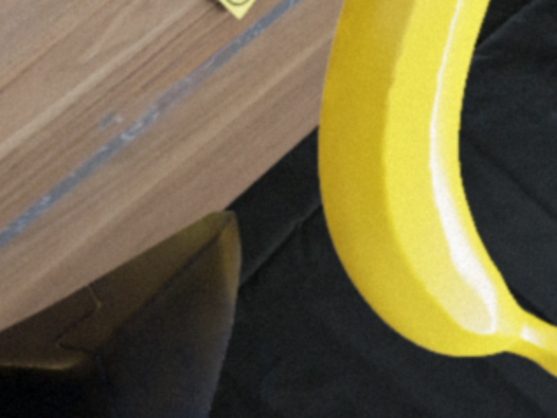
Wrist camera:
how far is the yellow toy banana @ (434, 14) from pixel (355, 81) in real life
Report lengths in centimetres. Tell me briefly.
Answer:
approx 2.3 cm
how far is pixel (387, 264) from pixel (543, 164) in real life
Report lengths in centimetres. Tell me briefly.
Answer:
approx 65.1 cm
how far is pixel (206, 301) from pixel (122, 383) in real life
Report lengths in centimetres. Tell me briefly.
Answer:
approx 2.5 cm
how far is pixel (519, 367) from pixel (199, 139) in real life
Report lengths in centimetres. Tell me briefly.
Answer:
approx 43.6 cm
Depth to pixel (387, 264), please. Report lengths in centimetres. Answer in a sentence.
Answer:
Its depth is about 13.9 cm.
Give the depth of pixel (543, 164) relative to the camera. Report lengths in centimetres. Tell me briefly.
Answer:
70.7 cm from the camera.
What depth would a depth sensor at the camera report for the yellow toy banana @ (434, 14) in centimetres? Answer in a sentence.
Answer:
I'd estimate 12.8 cm.
